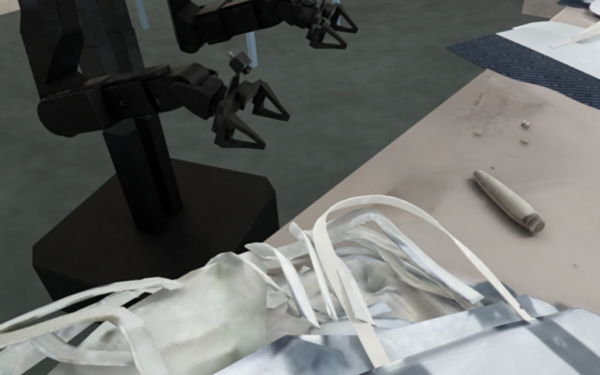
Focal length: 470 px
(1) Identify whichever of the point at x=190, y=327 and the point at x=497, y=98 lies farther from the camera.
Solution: the point at x=497, y=98
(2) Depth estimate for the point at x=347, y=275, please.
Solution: 43.8 cm
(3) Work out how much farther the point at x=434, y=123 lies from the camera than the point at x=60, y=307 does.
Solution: 56.6 cm
